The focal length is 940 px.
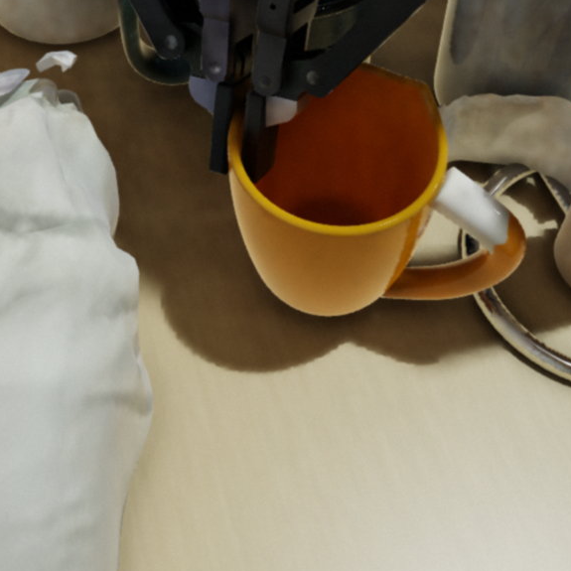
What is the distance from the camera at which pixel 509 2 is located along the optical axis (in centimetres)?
39.2

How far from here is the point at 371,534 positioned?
14.88 inches

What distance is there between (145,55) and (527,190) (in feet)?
0.67

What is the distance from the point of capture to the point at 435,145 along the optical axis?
36.1 cm

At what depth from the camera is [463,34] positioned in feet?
1.41

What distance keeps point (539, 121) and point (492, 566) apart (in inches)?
7.81

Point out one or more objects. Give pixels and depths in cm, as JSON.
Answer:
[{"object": "orange mug", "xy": [372, 214], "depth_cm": 43.4}]

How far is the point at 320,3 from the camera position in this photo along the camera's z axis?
50.5cm

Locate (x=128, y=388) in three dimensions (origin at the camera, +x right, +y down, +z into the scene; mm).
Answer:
(-56, 37, 344)

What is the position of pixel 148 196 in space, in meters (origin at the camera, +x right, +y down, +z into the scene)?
(-0.066, -0.043, 0.457)

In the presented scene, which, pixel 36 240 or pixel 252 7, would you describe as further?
pixel 252 7

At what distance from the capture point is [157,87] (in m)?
0.49

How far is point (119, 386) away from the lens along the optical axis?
336 mm

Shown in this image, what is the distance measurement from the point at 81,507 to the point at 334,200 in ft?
0.62

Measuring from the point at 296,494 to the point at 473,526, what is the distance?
71 mm

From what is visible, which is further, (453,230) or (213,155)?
(453,230)

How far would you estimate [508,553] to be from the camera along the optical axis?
14.83 inches
